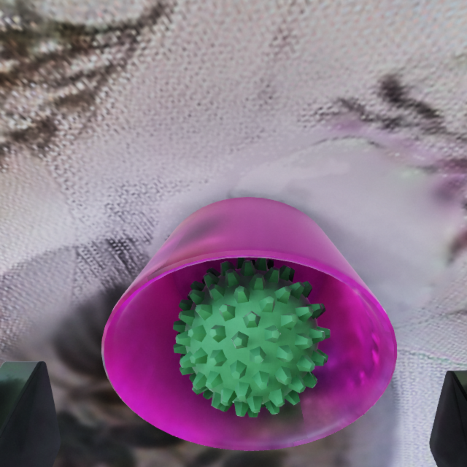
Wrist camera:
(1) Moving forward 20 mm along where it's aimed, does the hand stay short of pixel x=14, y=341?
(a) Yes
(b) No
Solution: a
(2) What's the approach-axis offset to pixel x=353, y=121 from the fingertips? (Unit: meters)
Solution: 0.017 m
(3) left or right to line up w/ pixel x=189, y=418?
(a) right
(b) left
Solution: b
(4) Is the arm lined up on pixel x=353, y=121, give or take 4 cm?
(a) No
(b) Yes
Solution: a
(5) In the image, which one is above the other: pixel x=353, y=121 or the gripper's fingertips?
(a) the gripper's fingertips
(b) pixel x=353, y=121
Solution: b
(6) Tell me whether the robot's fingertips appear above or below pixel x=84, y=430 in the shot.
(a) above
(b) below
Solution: a
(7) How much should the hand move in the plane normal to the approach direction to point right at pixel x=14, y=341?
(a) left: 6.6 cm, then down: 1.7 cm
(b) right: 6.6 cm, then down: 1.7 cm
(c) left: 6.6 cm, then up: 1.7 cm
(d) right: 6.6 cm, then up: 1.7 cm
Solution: a
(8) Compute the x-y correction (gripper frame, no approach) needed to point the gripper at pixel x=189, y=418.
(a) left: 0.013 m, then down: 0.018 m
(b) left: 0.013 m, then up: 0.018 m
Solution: a
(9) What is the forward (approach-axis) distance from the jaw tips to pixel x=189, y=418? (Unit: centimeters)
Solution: 0.6 cm
